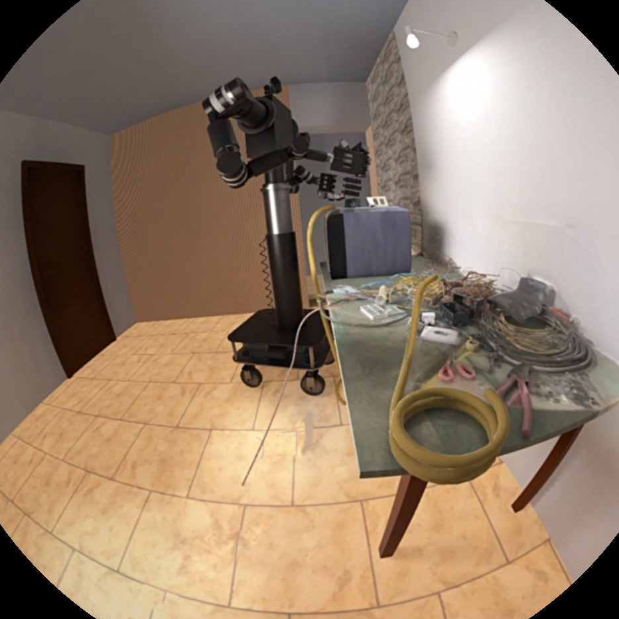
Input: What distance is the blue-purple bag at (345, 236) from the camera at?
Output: The camera is 1274 mm from the blue-purple bag at (345, 236).
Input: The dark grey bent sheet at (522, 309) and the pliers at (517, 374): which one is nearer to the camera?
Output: That would be the pliers.
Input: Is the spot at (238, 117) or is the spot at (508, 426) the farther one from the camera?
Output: It's the spot at (238, 117).
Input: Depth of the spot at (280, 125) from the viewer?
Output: 1164 mm or so.
